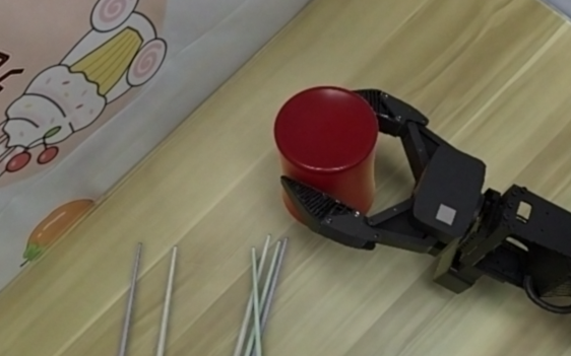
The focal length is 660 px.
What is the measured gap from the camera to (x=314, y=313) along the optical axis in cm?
75.4

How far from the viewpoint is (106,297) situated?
0.781 meters

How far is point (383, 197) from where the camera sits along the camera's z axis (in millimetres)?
775

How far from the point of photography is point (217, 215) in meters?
0.790

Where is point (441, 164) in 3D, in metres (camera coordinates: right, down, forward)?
(0.134, -0.012, 0.574)

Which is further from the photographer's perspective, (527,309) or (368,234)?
(527,309)

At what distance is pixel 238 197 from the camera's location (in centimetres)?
79.2

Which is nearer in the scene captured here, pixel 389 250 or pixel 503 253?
pixel 503 253

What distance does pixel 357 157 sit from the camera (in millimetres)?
548

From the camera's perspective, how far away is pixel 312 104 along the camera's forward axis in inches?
22.79

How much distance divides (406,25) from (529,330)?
37.8cm

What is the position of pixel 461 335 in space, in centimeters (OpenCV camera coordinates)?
(18.8, 16.7, 73.4)

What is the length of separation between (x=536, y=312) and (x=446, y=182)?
0.252 metres

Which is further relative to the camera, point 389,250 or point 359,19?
point 359,19

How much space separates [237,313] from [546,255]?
0.345 m

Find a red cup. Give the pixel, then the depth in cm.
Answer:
(344, 129), 56.4 cm

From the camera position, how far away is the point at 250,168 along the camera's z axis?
799mm

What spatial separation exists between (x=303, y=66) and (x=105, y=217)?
1.015 feet
